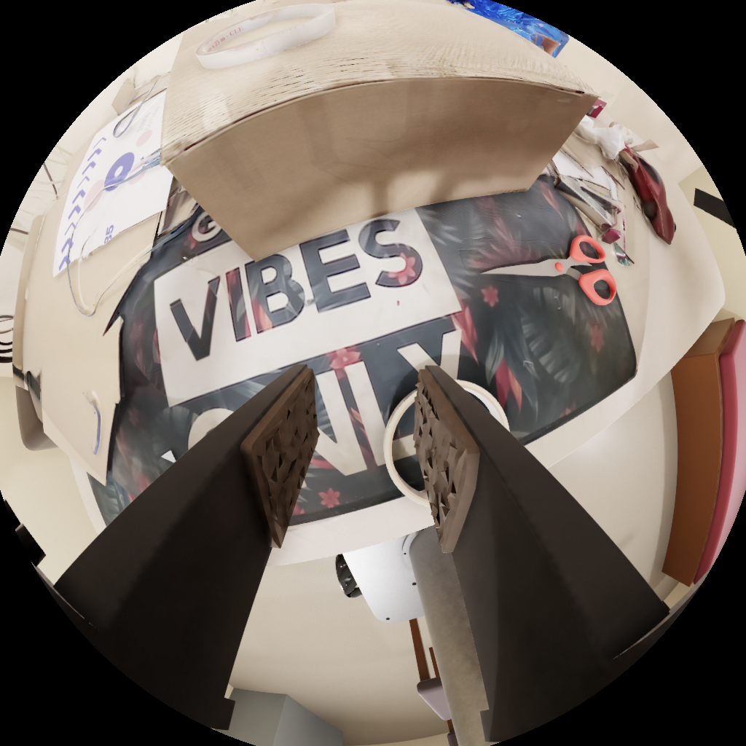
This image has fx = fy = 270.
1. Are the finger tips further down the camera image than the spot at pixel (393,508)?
No.
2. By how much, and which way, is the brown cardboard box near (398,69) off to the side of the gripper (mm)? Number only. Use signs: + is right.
14
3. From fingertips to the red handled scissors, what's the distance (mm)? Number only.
204
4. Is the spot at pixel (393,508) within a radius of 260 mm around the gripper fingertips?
Yes.
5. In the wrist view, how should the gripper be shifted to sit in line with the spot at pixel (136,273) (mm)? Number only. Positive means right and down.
[-222, -75]
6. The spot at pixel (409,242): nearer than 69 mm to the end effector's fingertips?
No.
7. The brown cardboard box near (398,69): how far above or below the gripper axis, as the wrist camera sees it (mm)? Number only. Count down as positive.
-144
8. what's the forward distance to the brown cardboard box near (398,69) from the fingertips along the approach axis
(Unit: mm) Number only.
23
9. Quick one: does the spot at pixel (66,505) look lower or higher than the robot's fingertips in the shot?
Lower.
